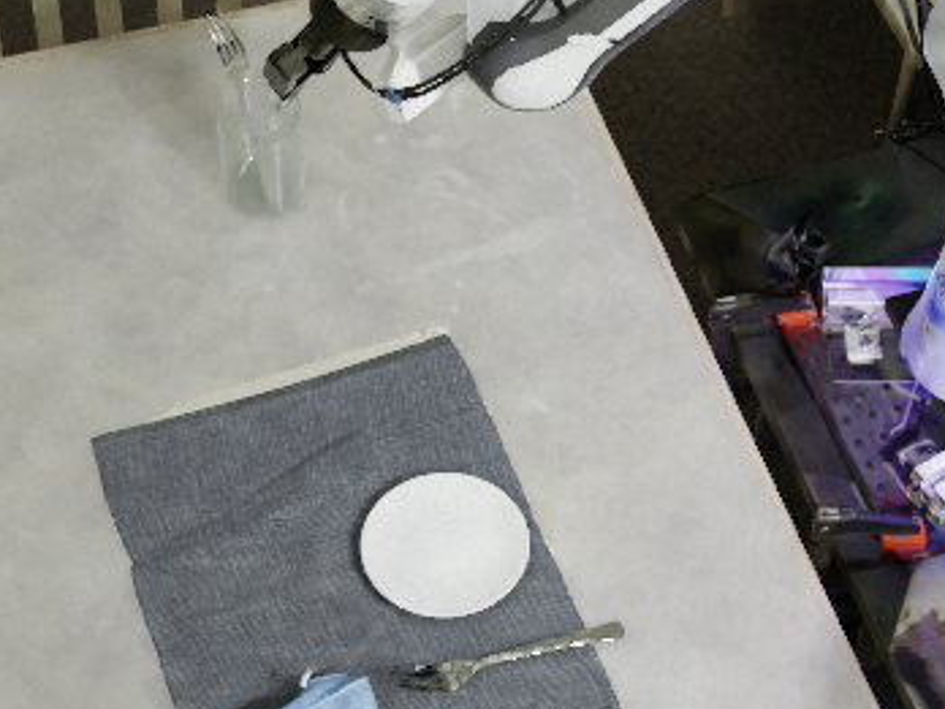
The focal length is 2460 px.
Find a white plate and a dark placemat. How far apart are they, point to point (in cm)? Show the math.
White plate: pixel (460, 536), depth ~ 205.6 cm
Dark placemat: pixel (278, 506), depth ~ 206.5 cm
Difference across the image ~ 15.6 cm
Depth difference = 206.5 - 205.6 = 0.9 cm
Total distance = sqrt(difference across the image**2 + depth difference**2) = sqrt(15.6**2 + 0.9**2) = 15.6 cm
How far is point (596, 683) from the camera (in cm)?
198.4
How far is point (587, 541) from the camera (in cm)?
207.2
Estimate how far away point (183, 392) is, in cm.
213.4
